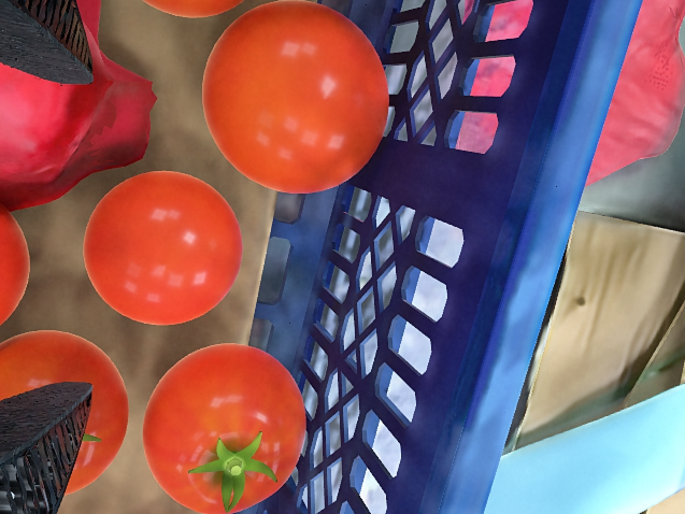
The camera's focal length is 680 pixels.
**Question:** Looking at this photo, what's the depth of the blue crate at (x=547, y=103)?
**Answer:** Estimated at 17.5 cm.

**Question:** Quick check: how far is the blue crate at (x=547, y=103) from pixel (x=534, y=50)?
**Answer:** Best guess: 2.2 cm.

**Question:** Compare the depth of the red tomato at (x=171, y=225) and pixel (x=534, y=50). Which is farther?
**Answer:** That's the red tomato at (x=171, y=225).

**Question:** Could you tell me how far apart the red tomato at (x=171, y=225) and pixel (x=225, y=69) really are?
**Answer:** My estimate is 5.7 cm.

**Question:** Work out how far pixel (x=99, y=79) is from the camera's viewpoint.
**Answer:** Depth: 23.2 cm.

**Question:** From the camera, how far is pixel (x=259, y=370)?
**Answer:** Somewhere near 26.5 cm.

